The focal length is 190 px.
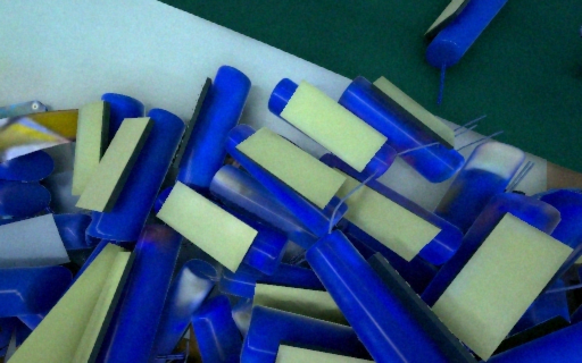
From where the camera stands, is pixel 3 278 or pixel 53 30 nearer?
pixel 3 278

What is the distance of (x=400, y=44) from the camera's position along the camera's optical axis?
121 millimetres

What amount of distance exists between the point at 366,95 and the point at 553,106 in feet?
0.408

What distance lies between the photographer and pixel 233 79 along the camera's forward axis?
94mm

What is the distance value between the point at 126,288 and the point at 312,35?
0.167 metres

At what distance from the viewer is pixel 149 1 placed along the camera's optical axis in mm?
121

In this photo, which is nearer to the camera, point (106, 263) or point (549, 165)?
point (106, 263)

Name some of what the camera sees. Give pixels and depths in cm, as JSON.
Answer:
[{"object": "battery", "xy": [388, 312], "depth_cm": 5.8}]

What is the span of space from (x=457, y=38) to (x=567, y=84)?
0.275ft

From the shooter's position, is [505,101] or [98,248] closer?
[98,248]

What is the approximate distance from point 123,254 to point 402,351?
10.9 centimetres

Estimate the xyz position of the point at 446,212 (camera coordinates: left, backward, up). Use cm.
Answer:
(-7.5, -9.2, -1.5)

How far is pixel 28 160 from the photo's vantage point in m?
0.099

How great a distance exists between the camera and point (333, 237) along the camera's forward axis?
7.1 centimetres

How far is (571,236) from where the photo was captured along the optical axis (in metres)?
0.072

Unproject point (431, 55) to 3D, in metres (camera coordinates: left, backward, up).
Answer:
(-0.083, -0.112, 0.075)

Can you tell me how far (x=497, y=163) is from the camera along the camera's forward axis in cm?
8.7

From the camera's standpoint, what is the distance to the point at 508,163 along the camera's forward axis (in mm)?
86
